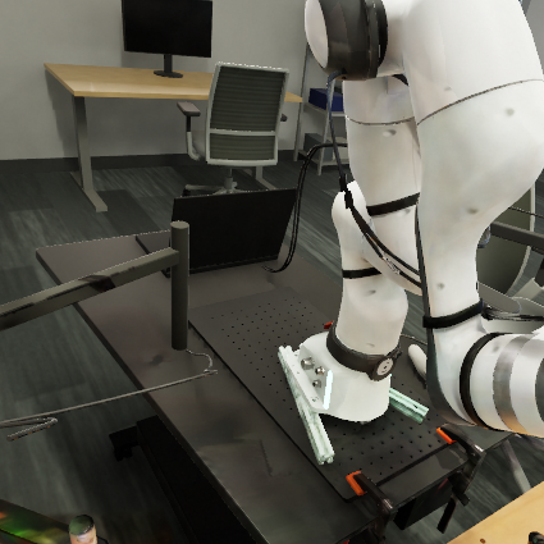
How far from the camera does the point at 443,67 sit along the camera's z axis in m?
0.41

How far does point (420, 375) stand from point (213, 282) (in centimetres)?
59.1

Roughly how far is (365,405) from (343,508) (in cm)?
17.9

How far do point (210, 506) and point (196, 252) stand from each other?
2.304 ft

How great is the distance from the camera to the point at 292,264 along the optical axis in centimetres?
151.1

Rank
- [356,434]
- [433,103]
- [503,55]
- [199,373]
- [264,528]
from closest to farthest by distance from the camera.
[503,55] < [433,103] < [264,528] < [356,434] < [199,373]

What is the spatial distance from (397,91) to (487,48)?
0.21 m

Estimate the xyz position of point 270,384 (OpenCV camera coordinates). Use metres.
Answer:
(-0.003, 0.226, 1.007)

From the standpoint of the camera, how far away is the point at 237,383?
3.354 ft

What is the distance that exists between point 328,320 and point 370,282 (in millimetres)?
428

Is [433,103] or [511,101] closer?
[511,101]

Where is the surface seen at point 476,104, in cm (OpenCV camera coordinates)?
(16.1, -13.1, 40.1)

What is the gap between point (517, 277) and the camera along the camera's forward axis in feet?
5.89

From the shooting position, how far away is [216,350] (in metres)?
1.08

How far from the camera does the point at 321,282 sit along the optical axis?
143.3 centimetres

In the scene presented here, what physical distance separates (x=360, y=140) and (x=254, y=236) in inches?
30.48

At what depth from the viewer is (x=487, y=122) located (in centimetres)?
40.0

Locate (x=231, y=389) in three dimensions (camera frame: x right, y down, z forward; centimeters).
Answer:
(-8.1, 23.4, 100.4)

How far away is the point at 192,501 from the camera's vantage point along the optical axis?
1.40 meters

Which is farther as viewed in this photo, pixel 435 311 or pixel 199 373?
pixel 199 373

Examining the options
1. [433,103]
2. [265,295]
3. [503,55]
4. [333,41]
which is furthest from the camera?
[265,295]

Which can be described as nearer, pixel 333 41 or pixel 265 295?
pixel 333 41

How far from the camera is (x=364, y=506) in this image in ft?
2.56
